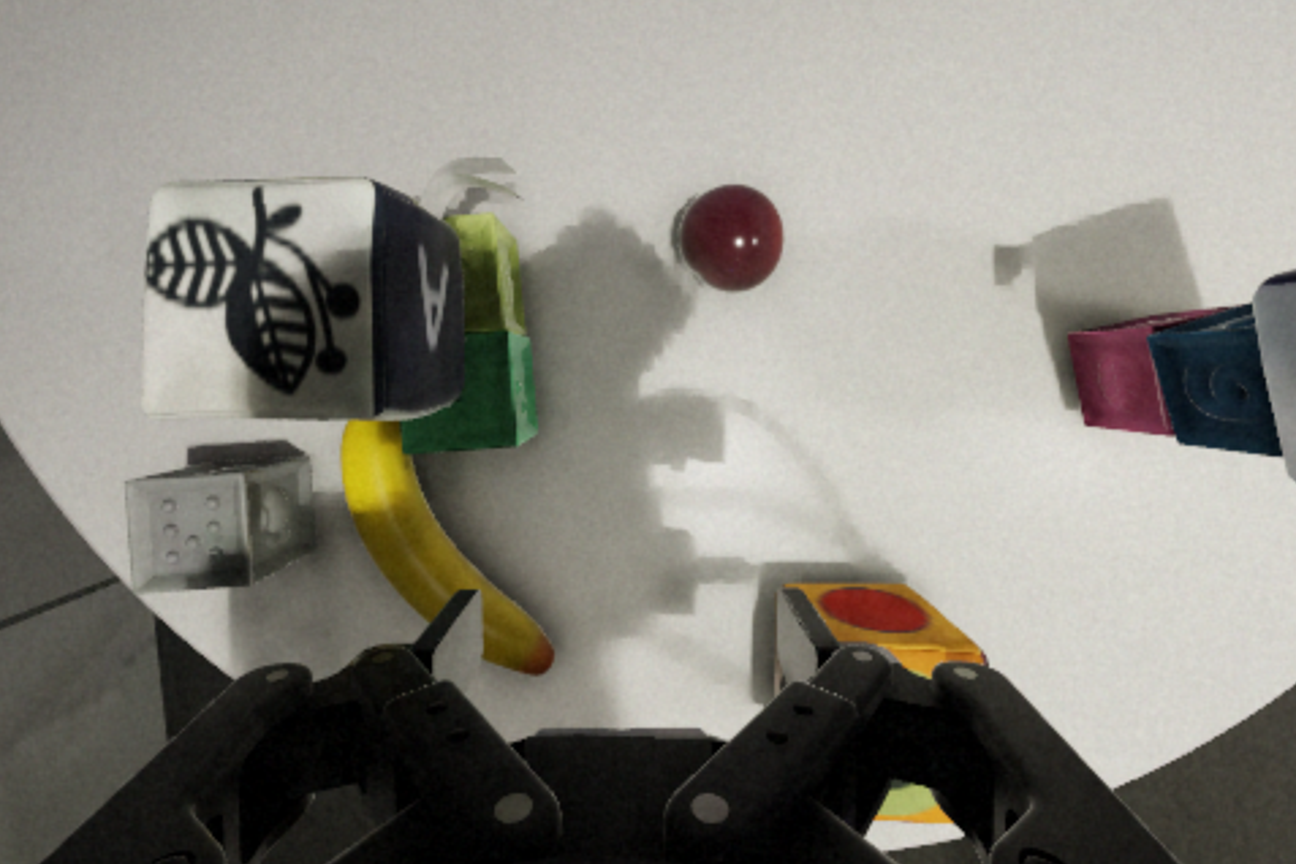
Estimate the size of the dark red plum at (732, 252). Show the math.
Physical span ~ 5.2 cm
Endpoints: (732, 184), (732, 292)
Span in pixels = 292 - 184 = 108 px
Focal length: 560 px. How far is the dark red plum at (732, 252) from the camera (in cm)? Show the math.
Depth = focal length * physical span / span in pixels = 560 * 5.2 / 108 = 27.0 cm
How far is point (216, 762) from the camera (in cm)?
8.7
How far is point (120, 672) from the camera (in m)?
0.959
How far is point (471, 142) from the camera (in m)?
0.310
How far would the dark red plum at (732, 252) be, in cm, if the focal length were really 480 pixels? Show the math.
Depth = focal length * physical span / span in pixels = 480 * 5.2 / 108 = 23.1 cm
